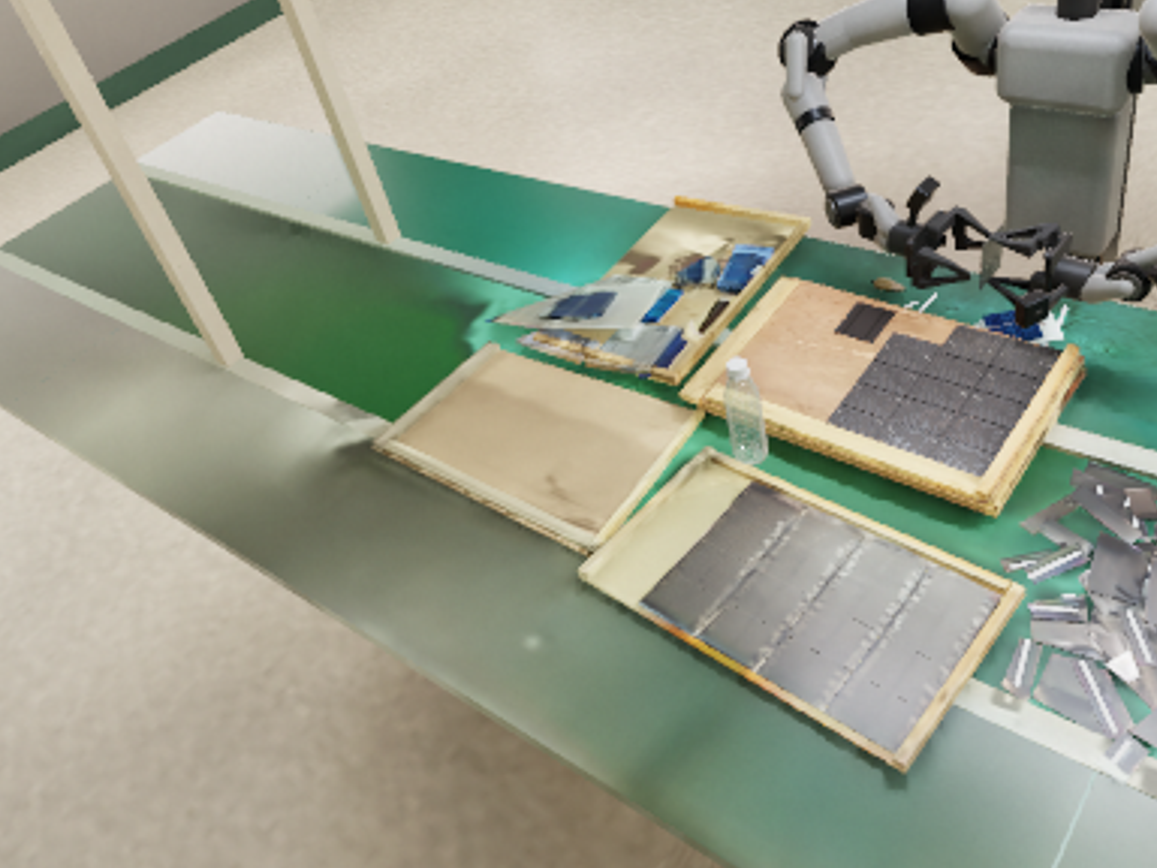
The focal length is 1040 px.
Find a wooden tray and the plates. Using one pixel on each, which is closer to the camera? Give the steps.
Wooden tray: pixel (718, 230), depth ≈ 204.0 cm
Plates: pixel (751, 595), depth ≈ 136.2 cm
Depths: 136.2 < 204.0
Closer: plates
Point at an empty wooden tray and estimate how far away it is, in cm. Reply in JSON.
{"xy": [586, 483], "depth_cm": 159.2}
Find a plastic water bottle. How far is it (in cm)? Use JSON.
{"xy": [745, 429], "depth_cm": 150.9}
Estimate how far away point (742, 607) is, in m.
1.350
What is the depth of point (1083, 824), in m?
1.071
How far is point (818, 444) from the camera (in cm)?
153.7
